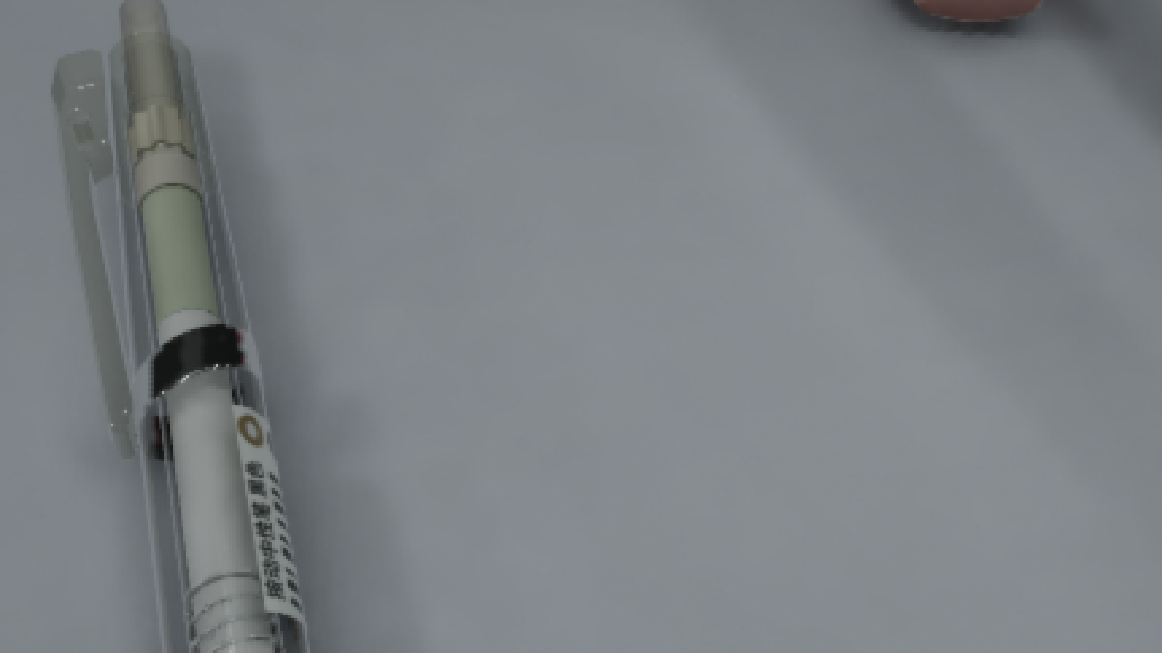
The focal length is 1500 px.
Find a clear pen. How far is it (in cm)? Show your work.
Position in the image: (241, 613)
Edges: (103, 399), (260, 371)
Apparent size = √((260 - 103)² + (399 - 371)²) = 159 px
Actual size ≈ 1.4 cm
Distance = focal length × actual size / apparent size = 1500 × 1.4 / 159 = 13.2 cm
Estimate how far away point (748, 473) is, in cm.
15.8
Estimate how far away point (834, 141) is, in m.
0.204
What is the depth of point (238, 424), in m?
0.134
